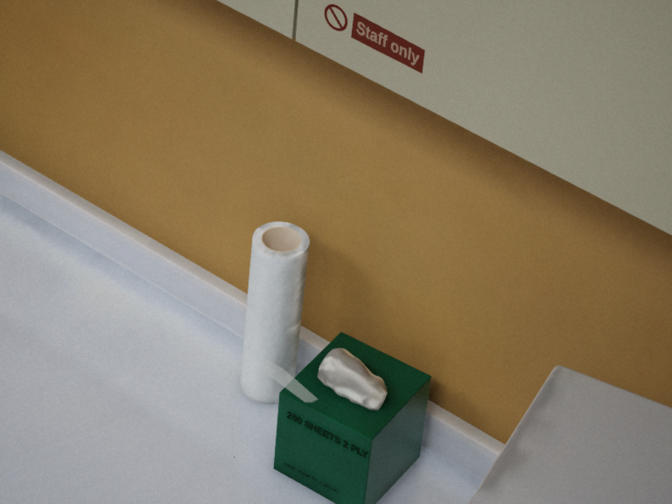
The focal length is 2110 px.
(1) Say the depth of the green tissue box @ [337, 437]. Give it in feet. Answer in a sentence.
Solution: It's about 7 feet away.
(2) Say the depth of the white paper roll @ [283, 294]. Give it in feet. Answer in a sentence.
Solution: It's about 7 feet away.
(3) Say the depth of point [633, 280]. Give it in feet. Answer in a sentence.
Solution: It's about 7 feet away.
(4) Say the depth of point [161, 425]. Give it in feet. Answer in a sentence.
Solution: It's about 7 feet away.
